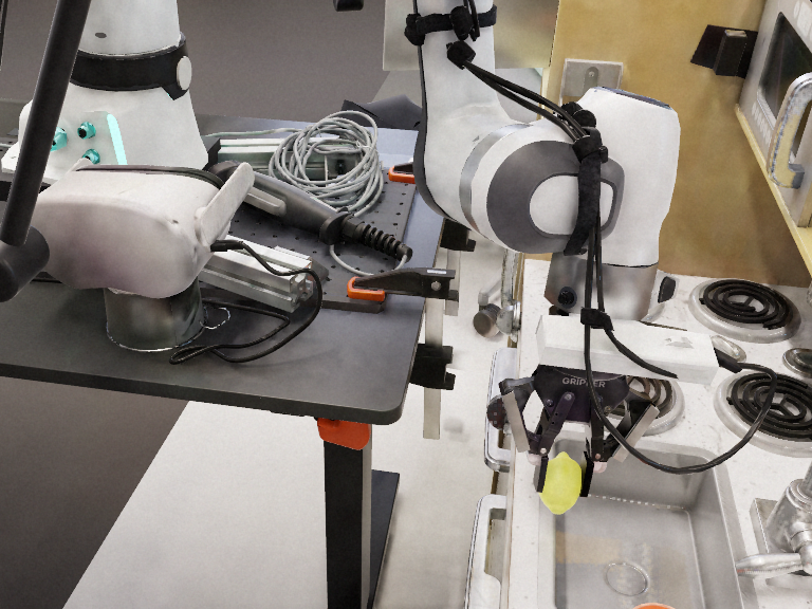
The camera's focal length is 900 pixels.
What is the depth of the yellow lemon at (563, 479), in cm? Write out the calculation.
Actual span ≈ 5.3 cm
Edges: (553, 512), (570, 457)
Span in the image = √((570 - 553)² + (512 - 457)²) = 58 px
Distance = focal length · actual span / span in the image = 900 · 5.3 / 58 = 82.2 cm
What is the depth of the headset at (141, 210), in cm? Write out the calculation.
Actual span ≈ 11.4 cm
Edges: (139, 294), (143, 165)
Span in the image = √((143 - 139)² + (294 - 165)²) = 129 px
Distance = focal length · actual span / span in the image = 900 · 11.4 / 129 = 79.5 cm
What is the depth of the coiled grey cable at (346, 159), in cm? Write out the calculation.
Actual span ≈ 11.8 cm
Edges: (293, 133), (379, 175)
Span in the image = √((379 - 293)² + (175 - 133)²) = 96 px
Distance = focal length · actual span / span in the image = 900 · 11.8 / 96 = 110.6 cm
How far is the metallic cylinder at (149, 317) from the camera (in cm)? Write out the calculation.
Actual span ≈ 11.1 cm
Edges: (105, 323), (224, 308)
Span in the image = √((224 - 105)² + (323 - 308)²) = 120 px
Distance = focal length · actual span / span in the image = 900 · 11.1 / 120 = 83.2 cm
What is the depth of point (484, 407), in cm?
184.2
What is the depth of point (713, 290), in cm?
117.4
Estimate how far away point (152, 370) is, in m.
0.80
